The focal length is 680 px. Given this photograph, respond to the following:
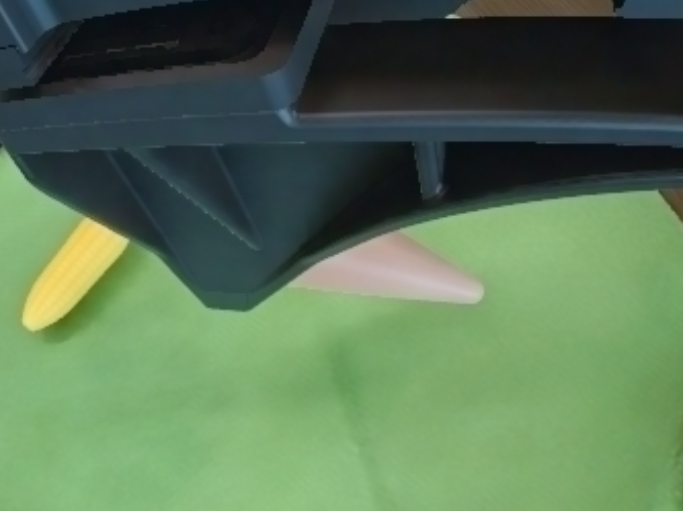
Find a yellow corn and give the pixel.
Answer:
(60,284)

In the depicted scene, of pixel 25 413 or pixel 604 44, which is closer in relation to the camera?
pixel 604 44

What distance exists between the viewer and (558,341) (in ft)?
0.69

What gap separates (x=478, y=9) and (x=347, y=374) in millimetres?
215

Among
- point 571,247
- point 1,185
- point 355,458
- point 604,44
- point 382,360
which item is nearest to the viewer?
point 604,44

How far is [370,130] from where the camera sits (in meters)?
0.07

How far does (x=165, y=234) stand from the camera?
0.439 ft

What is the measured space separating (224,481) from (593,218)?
159 mm

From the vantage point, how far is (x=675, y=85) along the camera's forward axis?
0.220 ft

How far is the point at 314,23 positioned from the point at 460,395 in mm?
145

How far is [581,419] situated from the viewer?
0.19 meters

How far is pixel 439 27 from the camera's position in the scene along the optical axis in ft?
0.27

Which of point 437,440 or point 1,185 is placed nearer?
point 437,440

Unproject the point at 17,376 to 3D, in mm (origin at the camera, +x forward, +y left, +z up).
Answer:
(207, 108, -42)

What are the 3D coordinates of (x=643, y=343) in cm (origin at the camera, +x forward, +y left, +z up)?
(20.8, -10.0, -2.9)

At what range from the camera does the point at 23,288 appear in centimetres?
22.9

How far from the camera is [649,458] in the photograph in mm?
184

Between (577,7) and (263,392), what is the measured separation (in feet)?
0.86
